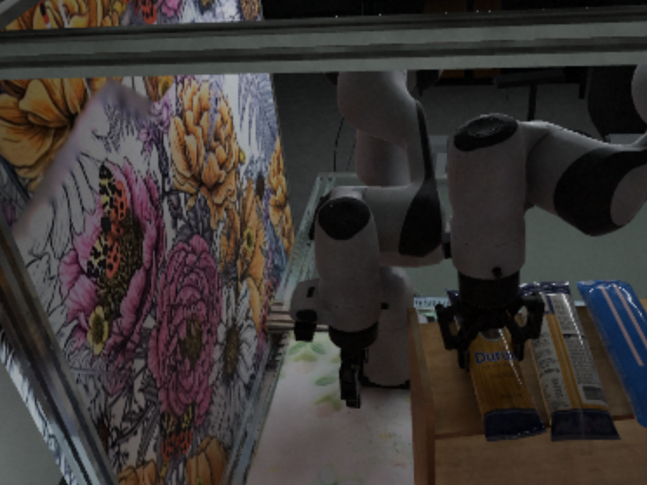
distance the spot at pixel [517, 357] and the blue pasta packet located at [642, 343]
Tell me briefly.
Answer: It's about 16.4 cm.
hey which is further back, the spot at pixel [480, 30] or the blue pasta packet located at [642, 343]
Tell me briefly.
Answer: The blue pasta packet located at [642, 343] is deeper.
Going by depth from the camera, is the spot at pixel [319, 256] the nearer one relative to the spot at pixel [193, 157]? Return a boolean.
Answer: true
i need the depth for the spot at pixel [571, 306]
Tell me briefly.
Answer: Its depth is about 106.5 cm.
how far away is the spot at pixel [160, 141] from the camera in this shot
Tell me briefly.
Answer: Approximately 117.7 cm.
